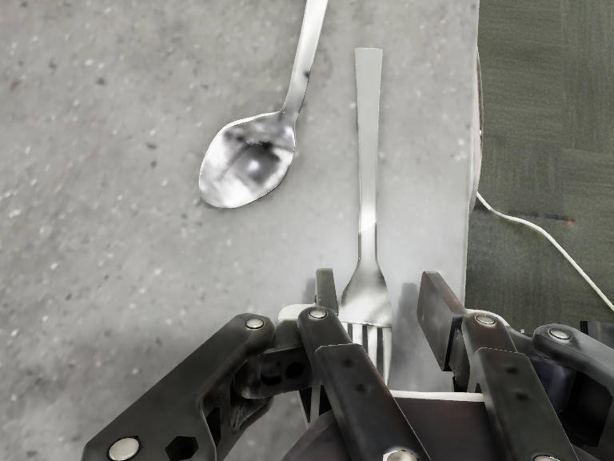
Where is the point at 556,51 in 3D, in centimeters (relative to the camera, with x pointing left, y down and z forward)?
(-81.2, -58.1, 133.0)

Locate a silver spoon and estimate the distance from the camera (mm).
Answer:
(241, 155), 184 mm

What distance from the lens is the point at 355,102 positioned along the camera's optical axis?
0.20m

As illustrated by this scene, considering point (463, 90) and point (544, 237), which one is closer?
point (463, 90)

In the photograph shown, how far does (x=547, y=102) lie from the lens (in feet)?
4.22

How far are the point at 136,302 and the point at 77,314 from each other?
25 millimetres

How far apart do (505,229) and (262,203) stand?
3.807ft

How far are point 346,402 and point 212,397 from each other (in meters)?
0.03

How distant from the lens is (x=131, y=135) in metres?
0.20

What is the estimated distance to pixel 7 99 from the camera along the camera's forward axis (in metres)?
0.20

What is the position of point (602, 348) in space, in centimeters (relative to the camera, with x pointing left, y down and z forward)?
(-7.8, 3.1, 10.8)

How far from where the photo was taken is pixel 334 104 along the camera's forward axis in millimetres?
203

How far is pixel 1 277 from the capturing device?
0.591 feet

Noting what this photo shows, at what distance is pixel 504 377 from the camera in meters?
0.09

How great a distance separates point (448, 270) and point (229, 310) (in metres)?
0.10

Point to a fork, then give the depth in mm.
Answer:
(372, 309), 172 mm

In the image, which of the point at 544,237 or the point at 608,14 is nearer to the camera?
the point at 544,237

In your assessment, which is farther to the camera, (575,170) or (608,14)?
(608,14)

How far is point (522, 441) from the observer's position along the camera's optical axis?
72mm
